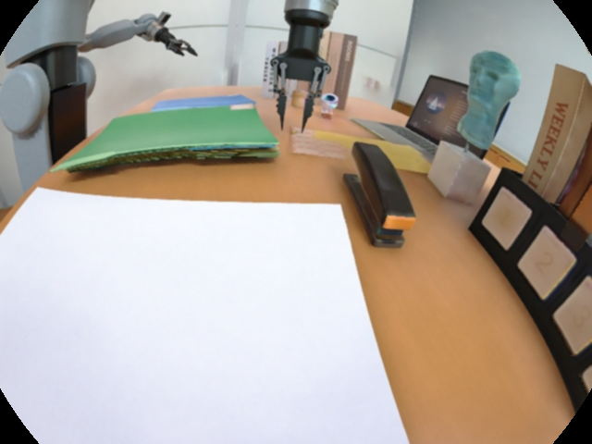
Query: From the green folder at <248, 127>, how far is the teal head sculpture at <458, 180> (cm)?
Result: 31.8 cm
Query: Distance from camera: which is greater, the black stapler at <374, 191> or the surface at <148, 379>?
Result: the black stapler at <374, 191>
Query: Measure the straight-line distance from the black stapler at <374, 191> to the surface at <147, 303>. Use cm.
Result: 18.1 cm
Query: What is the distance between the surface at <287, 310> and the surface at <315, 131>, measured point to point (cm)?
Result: 39.0 cm
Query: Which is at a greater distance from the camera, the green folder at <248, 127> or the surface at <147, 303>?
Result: the green folder at <248, 127>
